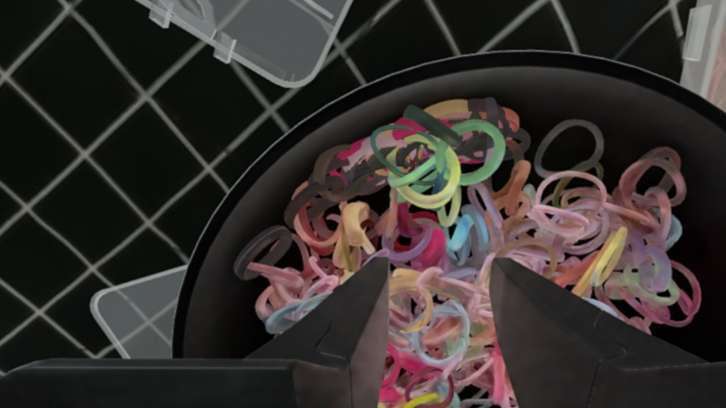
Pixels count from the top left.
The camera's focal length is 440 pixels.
The green rubber band @ (485,169) — depth?
(A) 13 cm
(B) 22 cm
Answer: (A) 13 cm
How long is a straight line from the fingertips to the surface at (692,345)?
(A) 28 cm
(B) 18 cm
(C) 11 cm
Answer: (C) 11 cm
Are you pointing at the green rubber band @ (485,169) closely enough that the miss is under 4.3 cm?
(A) Yes
(B) No
Answer: (A) Yes
